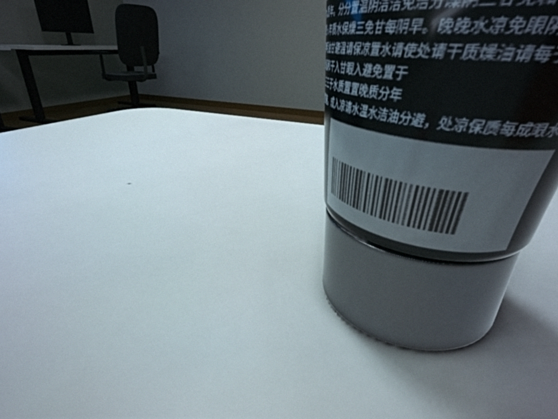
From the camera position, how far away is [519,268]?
105mm

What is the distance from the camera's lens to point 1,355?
7.7 centimetres

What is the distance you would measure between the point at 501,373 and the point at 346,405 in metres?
0.035

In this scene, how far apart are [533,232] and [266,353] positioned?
0.061 meters

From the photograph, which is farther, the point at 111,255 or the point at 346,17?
the point at 111,255

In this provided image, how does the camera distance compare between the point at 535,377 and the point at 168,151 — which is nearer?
the point at 535,377

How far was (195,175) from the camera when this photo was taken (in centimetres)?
17.9

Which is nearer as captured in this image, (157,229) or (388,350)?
(388,350)

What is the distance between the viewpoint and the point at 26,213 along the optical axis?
13.8 centimetres

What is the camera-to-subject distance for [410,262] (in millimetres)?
67

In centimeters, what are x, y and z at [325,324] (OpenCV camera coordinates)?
(1.1, 2.8, 8.4)

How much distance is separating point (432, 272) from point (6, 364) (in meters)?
0.089

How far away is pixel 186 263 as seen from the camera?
0.353 feet

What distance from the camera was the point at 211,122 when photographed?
296mm

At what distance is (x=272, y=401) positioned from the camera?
6.6 cm

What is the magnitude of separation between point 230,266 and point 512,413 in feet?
0.249

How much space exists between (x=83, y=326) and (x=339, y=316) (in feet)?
0.201

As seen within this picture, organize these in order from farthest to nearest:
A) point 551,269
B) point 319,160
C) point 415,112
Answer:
point 319,160 → point 551,269 → point 415,112

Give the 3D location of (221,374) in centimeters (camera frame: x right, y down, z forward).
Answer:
(-1.2, 3.4, 7.2)

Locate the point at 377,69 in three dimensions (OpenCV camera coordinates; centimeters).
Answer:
(1.8, -2.6, 6.3)

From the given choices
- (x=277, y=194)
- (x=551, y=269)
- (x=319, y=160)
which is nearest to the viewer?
(x=551, y=269)

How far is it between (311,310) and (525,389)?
0.156 feet

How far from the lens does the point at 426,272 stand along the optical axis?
67 millimetres
